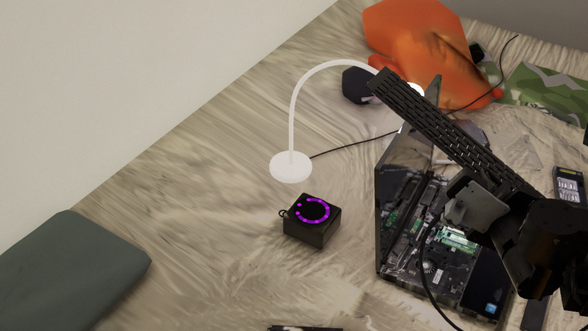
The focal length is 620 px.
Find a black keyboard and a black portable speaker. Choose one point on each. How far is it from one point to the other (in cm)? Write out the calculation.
Black keyboard: at (432, 126), depth ≈ 91.5 cm
Black portable speaker: at (315, 227), depth ≈ 125.0 cm
Gap in the image plane ≈ 24.2 cm
Depth gap = 125.0 - 91.5 = 33.5 cm
Straight-line distance = √(gap in the image plane² + depth gap²) = √(24.2² + 33.5²) = 41.3 cm
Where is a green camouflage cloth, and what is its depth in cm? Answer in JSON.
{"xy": [533, 95], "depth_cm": 168.6}
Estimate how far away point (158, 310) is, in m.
1.164
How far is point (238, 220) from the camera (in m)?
1.336
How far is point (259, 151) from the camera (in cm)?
150.4
